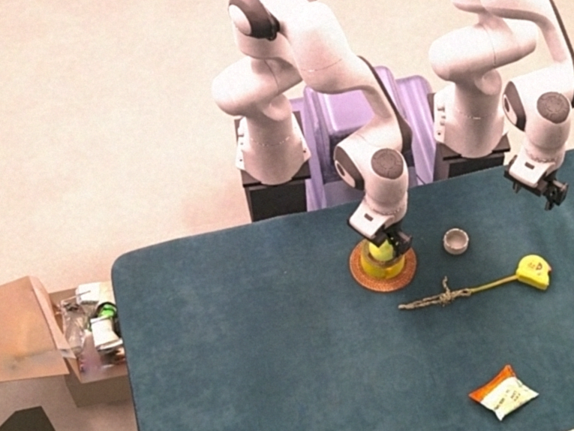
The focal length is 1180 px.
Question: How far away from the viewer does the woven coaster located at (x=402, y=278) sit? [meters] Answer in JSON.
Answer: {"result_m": 2.73}

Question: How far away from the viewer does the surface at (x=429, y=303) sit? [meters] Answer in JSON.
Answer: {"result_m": 2.69}

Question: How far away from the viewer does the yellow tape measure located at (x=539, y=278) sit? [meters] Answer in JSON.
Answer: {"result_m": 2.67}

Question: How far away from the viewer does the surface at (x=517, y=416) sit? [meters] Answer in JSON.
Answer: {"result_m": 2.53}

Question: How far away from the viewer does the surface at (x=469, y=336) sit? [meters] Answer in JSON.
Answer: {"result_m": 2.64}

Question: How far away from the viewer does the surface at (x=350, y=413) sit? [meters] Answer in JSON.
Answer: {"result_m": 2.56}

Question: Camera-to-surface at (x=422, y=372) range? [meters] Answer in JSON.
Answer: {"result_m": 2.60}

